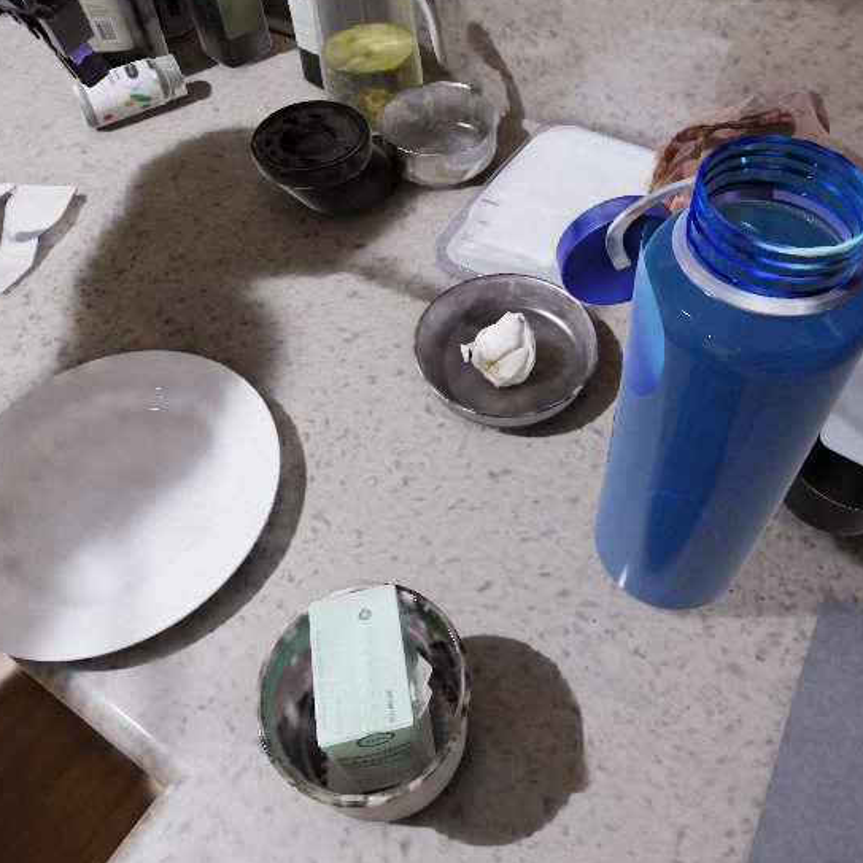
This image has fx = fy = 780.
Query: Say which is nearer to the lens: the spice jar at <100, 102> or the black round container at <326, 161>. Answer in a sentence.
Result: Comparing the spice jar at <100, 102> and the black round container at <326, 161>, the smaller distance from the camera belongs to the black round container.
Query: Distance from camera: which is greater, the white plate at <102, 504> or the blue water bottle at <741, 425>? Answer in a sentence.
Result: Checking the white plate at <102, 504> against the blue water bottle at <741, 425>, the farther from the camera turns out to be the white plate.
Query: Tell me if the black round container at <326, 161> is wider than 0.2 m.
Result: Nope.
